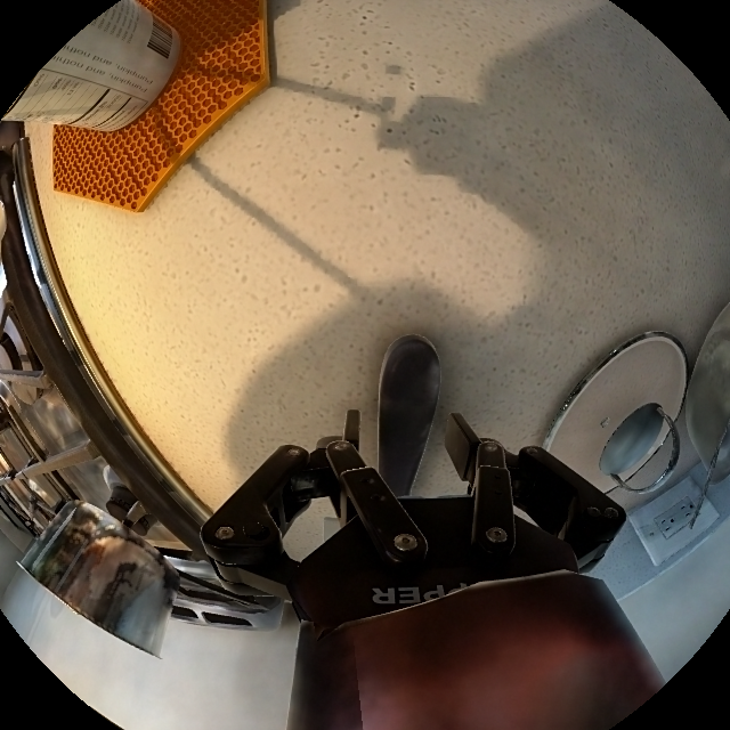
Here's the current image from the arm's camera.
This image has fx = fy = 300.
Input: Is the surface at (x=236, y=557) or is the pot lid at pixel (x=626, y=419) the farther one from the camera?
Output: pot lid at pixel (x=626, y=419)
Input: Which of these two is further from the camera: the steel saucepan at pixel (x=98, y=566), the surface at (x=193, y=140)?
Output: steel saucepan at pixel (x=98, y=566)
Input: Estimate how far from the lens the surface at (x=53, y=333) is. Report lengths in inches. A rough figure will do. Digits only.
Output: 5
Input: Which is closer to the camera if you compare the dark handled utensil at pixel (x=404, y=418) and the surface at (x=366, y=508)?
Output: surface at (x=366, y=508)
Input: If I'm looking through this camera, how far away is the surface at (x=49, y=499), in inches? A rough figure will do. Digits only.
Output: 14
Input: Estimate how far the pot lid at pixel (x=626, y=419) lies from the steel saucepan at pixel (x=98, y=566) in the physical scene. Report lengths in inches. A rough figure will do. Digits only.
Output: 17
